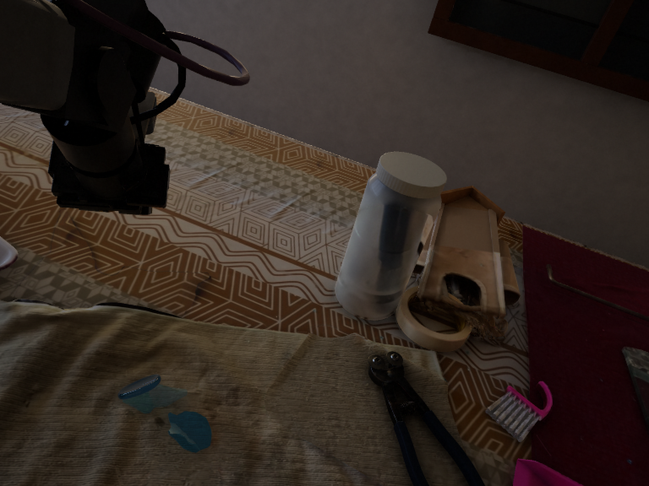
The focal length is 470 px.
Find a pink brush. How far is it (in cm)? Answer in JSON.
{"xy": [519, 409], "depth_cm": 54.7}
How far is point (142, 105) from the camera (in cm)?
45.6
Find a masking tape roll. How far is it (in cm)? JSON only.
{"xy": [417, 333], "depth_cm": 60.0}
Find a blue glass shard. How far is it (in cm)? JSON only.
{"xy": [186, 424], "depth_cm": 44.8}
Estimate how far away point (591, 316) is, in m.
0.74
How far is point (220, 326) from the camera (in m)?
0.55
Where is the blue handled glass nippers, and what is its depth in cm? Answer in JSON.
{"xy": [385, 377], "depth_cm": 53.2}
